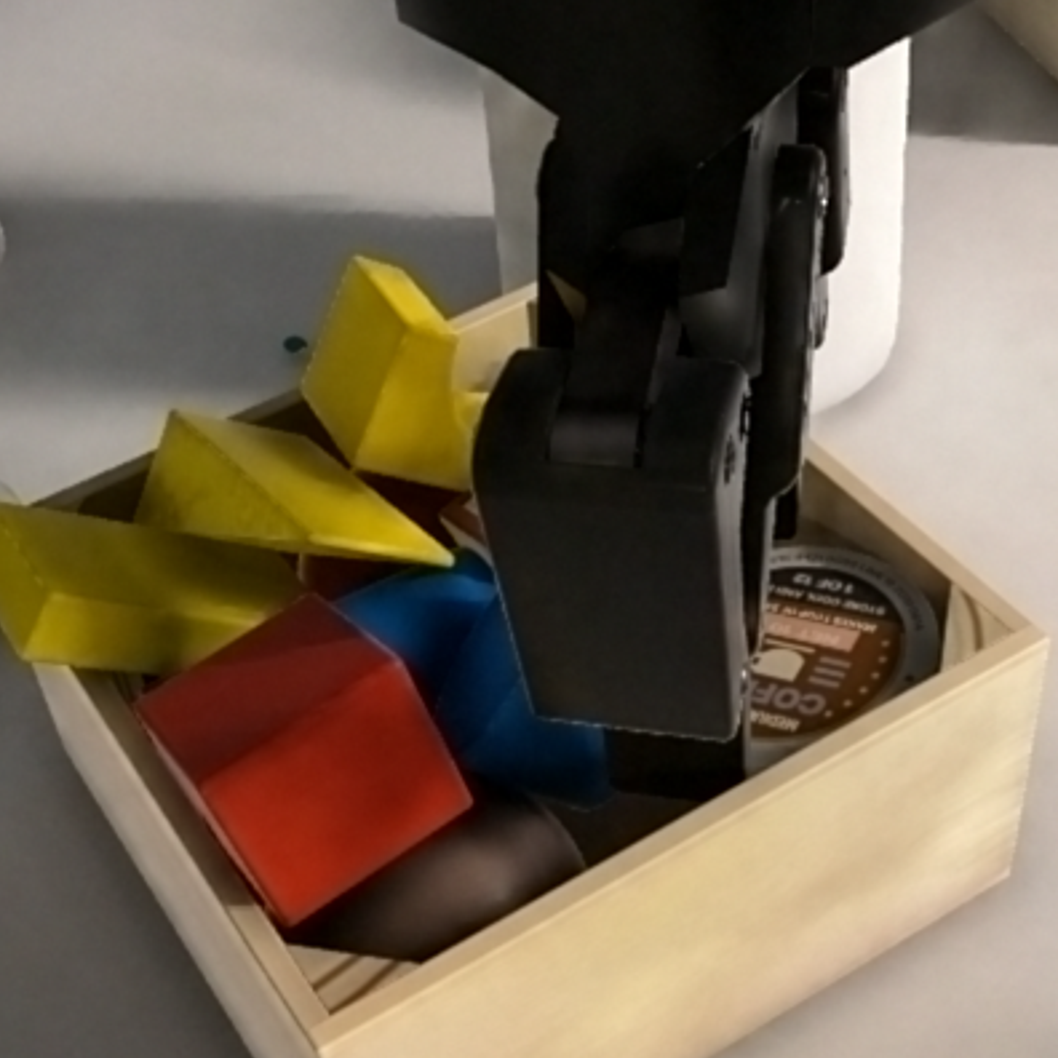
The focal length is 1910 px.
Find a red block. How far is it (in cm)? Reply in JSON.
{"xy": [356, 786], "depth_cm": 27.2}
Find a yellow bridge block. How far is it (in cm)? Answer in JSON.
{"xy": [388, 372], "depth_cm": 32.0}
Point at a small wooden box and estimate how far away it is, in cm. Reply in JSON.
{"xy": [741, 915], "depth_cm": 29.8}
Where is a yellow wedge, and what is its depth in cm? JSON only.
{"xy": [233, 503], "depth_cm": 31.9}
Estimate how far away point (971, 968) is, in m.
0.330
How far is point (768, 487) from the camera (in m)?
0.246
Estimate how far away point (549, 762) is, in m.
0.303
